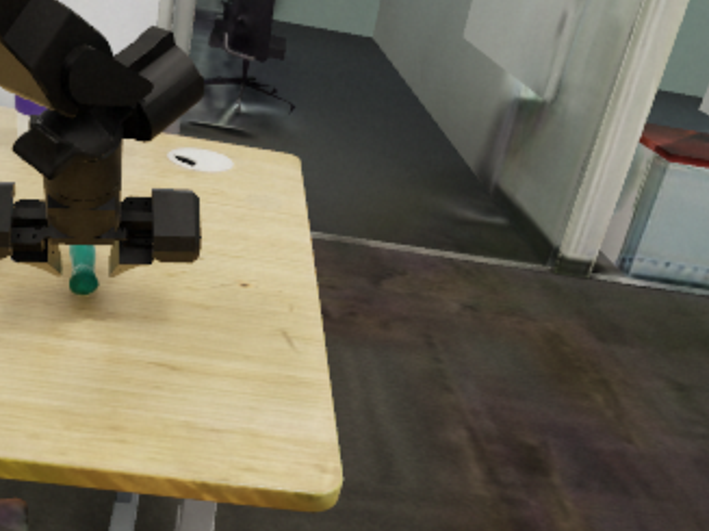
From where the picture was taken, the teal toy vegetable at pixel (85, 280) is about 28 in away.
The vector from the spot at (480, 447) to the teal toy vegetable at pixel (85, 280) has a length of 61 in.
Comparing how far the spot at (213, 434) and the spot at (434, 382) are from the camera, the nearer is the spot at (213, 434).
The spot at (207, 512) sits 39 in from the camera.
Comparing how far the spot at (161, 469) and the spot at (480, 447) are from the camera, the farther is the spot at (480, 447).
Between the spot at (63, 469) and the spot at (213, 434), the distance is 4 in.
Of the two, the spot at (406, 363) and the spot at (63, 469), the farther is the spot at (406, 363).
